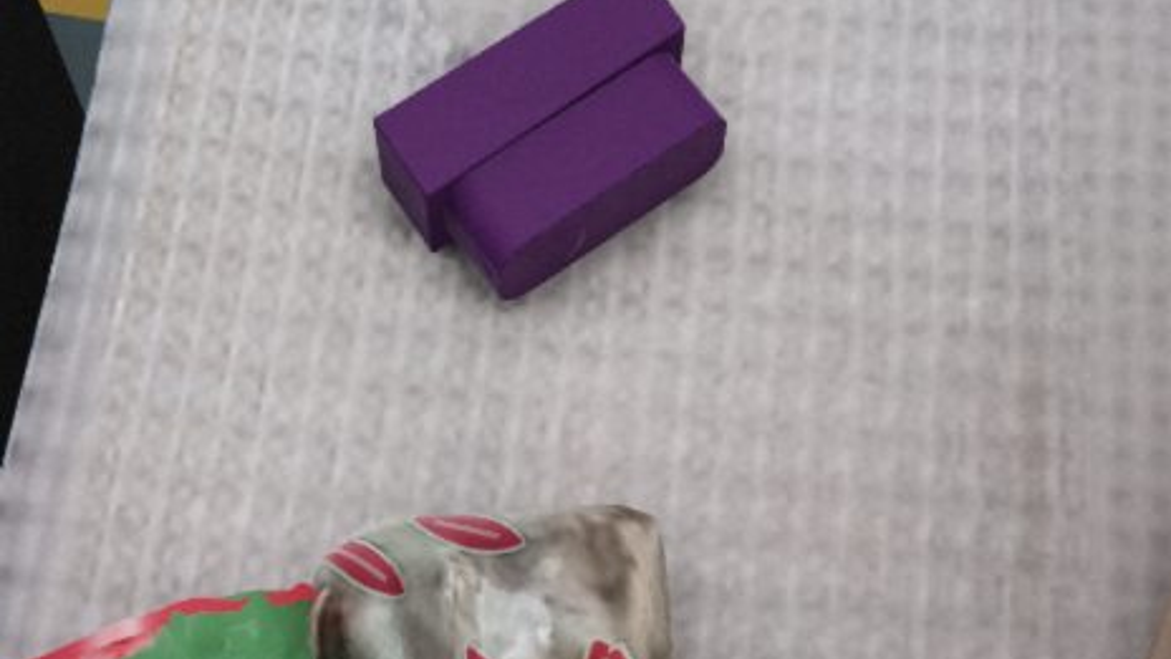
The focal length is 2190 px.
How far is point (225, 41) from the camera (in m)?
0.454
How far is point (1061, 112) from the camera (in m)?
0.456
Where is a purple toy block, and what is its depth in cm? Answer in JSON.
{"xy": [566, 124], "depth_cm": 42.1}
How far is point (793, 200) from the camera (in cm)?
44.5
